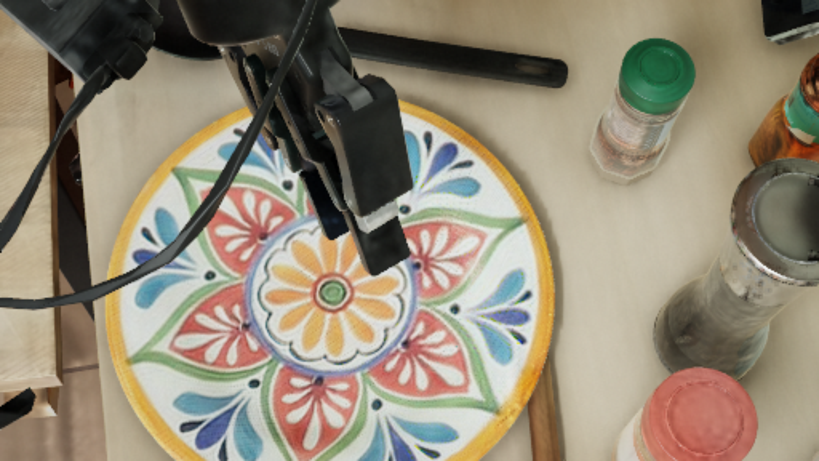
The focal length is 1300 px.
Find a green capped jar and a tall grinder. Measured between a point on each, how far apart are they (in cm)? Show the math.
Green capped jar: at (618, 157), depth ~ 78.6 cm
Tall grinder: at (714, 317), depth ~ 70.4 cm
Difference in the image plane ~ 9.9 cm
Depth difference = 78.6 - 70.4 = 8.2 cm
Distance = sqrt(difference in the image plane**2 + depth difference**2) = sqrt(9.9**2 + 8.2**2) = 12.9 cm
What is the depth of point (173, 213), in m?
0.792
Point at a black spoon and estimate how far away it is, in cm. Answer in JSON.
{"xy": [379, 53], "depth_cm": 84.0}
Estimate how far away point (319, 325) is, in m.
0.779
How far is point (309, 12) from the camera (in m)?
0.431
